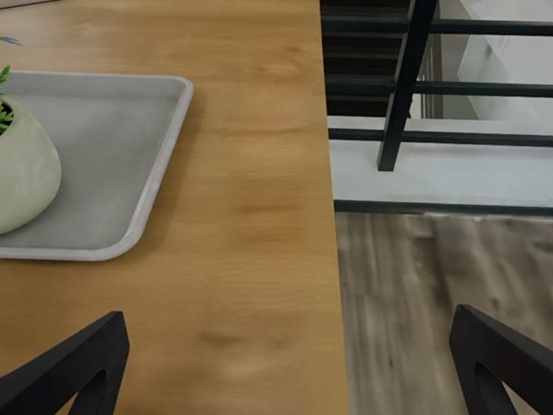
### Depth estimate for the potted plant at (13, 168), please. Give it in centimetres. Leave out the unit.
32.5

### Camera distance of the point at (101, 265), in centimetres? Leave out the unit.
34.0

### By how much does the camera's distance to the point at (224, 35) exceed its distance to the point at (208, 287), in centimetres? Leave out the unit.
29.8

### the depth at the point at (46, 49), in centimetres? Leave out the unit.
59.2

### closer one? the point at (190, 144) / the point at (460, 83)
point at (190, 144)

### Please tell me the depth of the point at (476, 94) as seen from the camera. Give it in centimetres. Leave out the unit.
117.5

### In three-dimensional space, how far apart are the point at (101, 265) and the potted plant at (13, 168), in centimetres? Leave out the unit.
10.2

